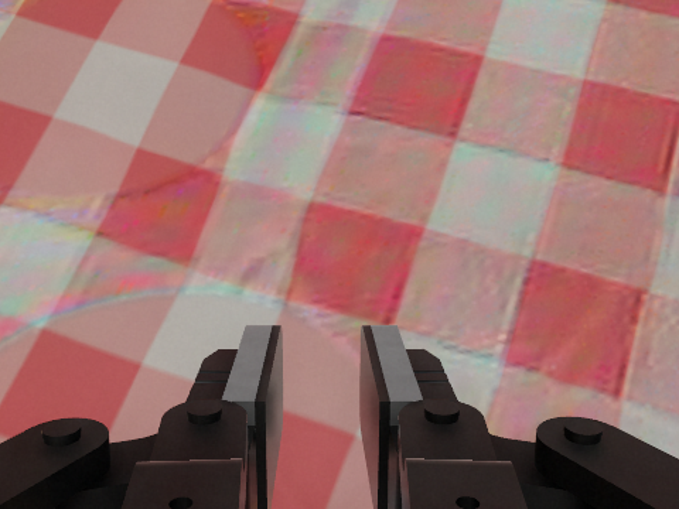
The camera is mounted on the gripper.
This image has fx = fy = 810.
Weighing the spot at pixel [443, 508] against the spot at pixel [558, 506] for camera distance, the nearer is the spot at pixel [443, 508].
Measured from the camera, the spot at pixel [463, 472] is 3.6in away.
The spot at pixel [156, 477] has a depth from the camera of 3.5in.
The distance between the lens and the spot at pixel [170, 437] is 4.3in.
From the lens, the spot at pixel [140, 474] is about 3.5in away.
